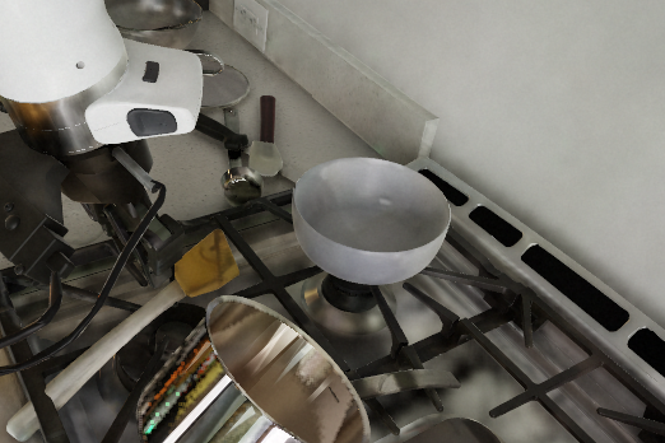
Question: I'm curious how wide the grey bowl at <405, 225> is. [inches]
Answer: 7.0

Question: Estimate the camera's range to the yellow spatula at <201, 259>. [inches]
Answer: 28.8

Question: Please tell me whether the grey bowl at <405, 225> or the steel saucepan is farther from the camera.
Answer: grey bowl

